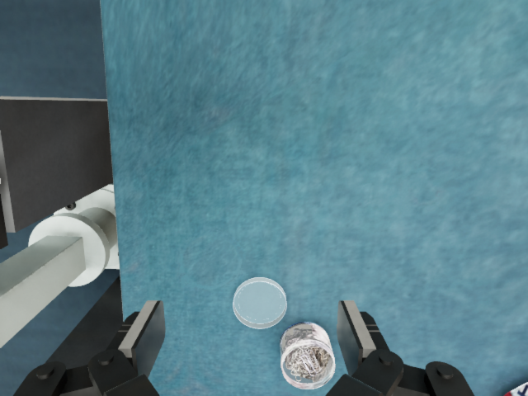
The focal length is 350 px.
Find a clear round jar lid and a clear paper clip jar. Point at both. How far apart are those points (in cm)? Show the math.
Clear round jar lid: pixel (266, 301), depth ≈ 39.6 cm
Clear paper clip jar: pixel (304, 331), depth ≈ 38.7 cm
Offset in the image plane ≈ 5.2 cm
Depth offset = 39.6 - 38.7 = 0.9 cm
Total distance = √(offset in the image plane² + depth offset²) = √(5.2² + 0.9²) = 5.3 cm
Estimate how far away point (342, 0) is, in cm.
31.6
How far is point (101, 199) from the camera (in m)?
0.896
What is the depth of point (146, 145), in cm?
35.1
